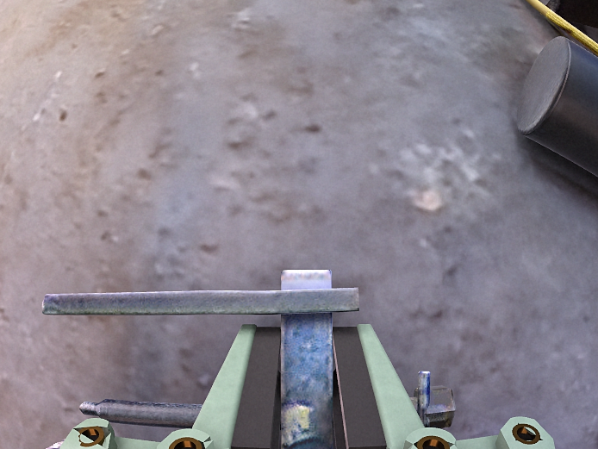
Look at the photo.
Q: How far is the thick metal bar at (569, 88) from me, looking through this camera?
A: About 10.7 cm.
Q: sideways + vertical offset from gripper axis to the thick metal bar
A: Right 10.0 cm, up 9.4 cm.
